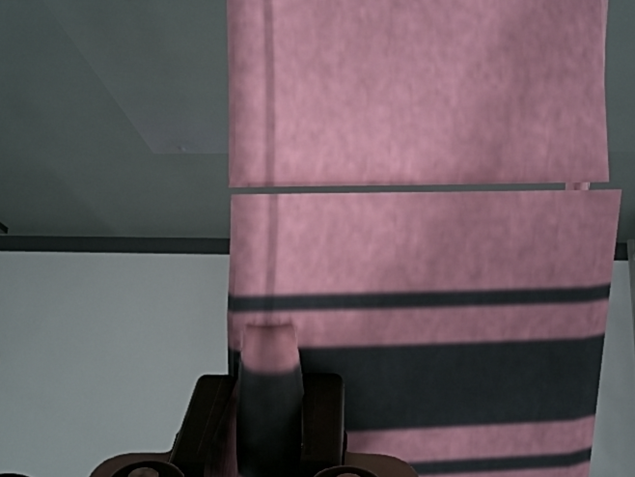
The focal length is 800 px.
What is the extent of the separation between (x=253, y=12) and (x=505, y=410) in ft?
0.317

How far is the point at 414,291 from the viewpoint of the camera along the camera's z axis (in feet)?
0.524

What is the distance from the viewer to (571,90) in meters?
0.165

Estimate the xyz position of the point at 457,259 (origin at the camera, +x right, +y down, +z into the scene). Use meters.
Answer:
(0.028, 0.004, 0.159)

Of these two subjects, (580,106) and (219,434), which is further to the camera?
(580,106)

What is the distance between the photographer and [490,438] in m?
0.171

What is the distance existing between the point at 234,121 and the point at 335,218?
0.089 feet

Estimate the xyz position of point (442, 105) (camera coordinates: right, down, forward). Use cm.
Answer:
(2.5, -2.7, 16.2)

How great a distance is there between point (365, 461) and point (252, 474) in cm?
2.4

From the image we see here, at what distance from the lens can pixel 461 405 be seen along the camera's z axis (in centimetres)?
16.8

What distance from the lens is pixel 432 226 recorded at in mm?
157

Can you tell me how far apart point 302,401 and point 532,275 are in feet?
0.175

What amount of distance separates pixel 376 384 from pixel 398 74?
0.205 feet

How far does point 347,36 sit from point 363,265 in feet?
0.149

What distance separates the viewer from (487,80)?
0.536 feet

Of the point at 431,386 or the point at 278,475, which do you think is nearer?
the point at 278,475

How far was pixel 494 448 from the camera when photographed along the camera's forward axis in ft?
0.562

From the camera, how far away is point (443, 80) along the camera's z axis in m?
0.162

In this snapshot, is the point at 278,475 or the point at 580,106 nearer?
the point at 278,475

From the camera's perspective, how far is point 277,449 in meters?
0.143

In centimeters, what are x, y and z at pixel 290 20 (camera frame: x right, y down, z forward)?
(-0.5, -4.3, 15.9)
